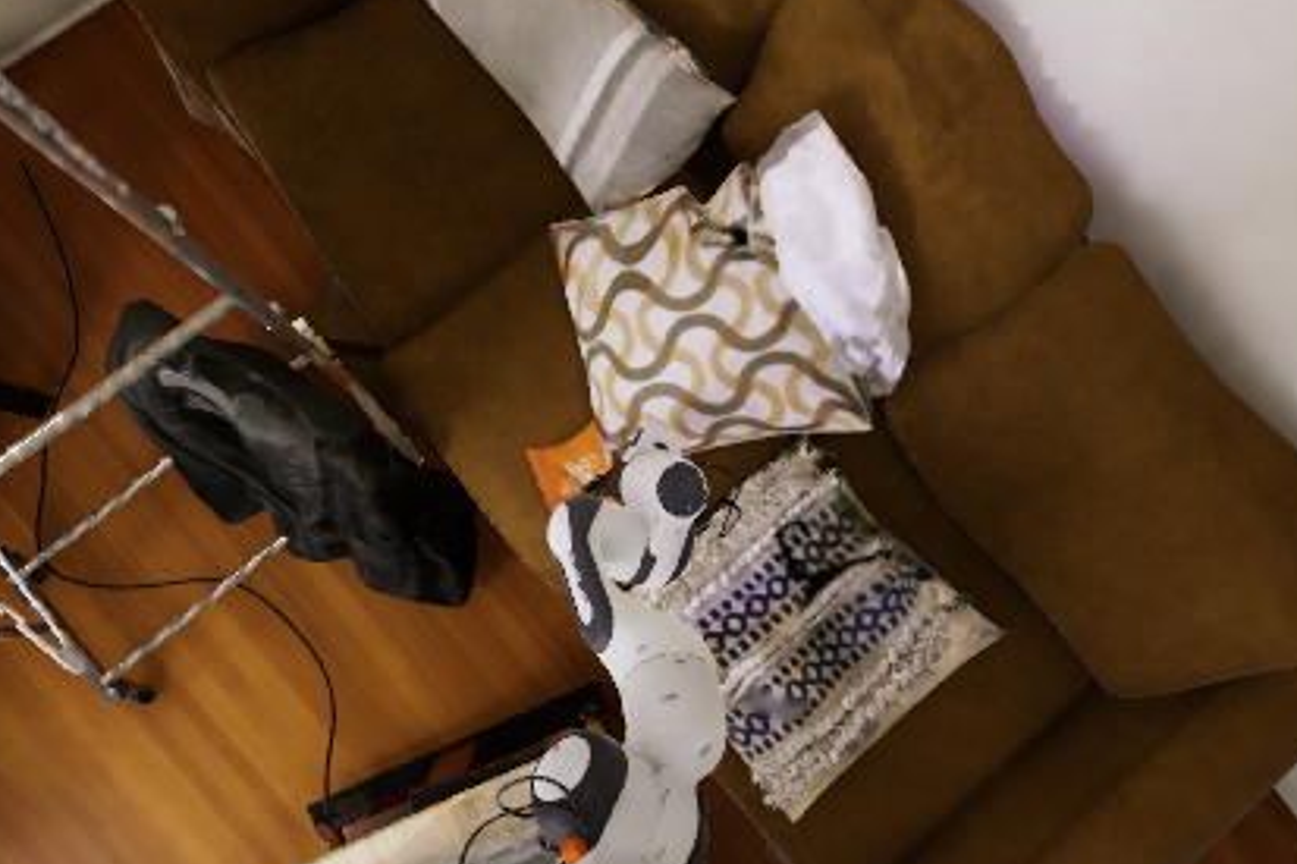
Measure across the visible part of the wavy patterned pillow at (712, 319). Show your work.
True size ≈ 41.5 cm
Endpoints: (680, 185), (741, 439)
Size in pixels = sqrt((741 - 680)^2 + (439 - 185)^2) = 261 px
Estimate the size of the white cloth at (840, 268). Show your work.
True size ≈ 40.1 cm
Endpoints: (782, 133), (893, 389)
Size in pixels = sqrt((893 - 782)^2 + (389 - 133)^2) = 279 px
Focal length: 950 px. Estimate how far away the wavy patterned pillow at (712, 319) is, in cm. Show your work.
Distance from the camera = focal length * true size / size in pixels = 950 * 41.5 / 261 = 151.1 cm
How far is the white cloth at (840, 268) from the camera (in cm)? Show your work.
Distance from the camera = focal length * true size / size in pixels = 950 * 40.1 / 279 = 136.5 cm
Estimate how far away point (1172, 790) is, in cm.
151.0
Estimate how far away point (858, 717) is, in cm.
151.1
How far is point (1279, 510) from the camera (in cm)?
133.1
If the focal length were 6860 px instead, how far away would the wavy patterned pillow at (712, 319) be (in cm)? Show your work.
Distance from the camera = focal length * true size / size in pixels = 6860 * 41.5 / 261 = 1090.8 cm
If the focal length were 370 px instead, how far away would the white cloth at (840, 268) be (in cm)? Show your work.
Distance from the camera = focal length * true size / size in pixels = 370 * 40.1 / 279 = 53.2 cm
